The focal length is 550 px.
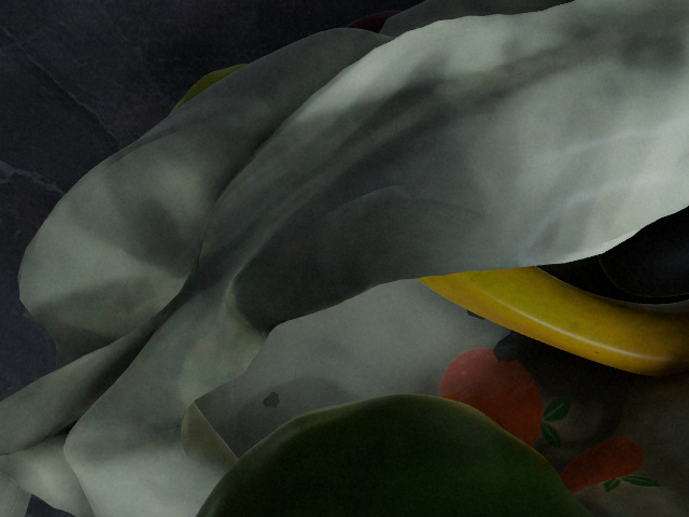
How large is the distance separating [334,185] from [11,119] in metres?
0.209

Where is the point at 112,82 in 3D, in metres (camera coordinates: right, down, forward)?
(-0.102, -0.078, 0.242)

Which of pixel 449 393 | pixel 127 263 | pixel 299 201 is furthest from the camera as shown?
pixel 449 393

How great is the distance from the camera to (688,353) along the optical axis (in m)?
0.191

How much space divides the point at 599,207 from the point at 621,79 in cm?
2.7

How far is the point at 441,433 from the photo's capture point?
0.079 m

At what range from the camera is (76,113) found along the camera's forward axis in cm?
24.3

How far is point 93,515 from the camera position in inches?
6.03

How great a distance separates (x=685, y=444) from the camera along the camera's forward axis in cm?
17.5

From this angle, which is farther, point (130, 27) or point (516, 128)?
point (130, 27)

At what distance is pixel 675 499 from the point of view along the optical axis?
16.3 centimetres

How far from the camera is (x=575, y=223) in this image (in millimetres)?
124

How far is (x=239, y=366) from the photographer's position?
12.0 centimetres

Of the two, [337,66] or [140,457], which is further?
[337,66]

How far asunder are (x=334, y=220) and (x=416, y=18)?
0.319ft

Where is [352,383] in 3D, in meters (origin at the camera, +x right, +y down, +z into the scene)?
(0.003, 0.052, 0.229)

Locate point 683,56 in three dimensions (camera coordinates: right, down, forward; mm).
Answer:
(70, -42, 114)

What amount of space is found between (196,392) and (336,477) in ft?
0.180

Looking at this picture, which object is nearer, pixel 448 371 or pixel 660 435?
pixel 660 435

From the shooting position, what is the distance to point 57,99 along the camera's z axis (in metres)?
0.243

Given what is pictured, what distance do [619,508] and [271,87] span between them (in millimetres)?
161

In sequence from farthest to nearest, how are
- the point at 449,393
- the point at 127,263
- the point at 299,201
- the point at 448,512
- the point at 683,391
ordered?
the point at 449,393 > the point at 683,391 > the point at 127,263 > the point at 299,201 > the point at 448,512

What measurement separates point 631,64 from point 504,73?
26 millimetres
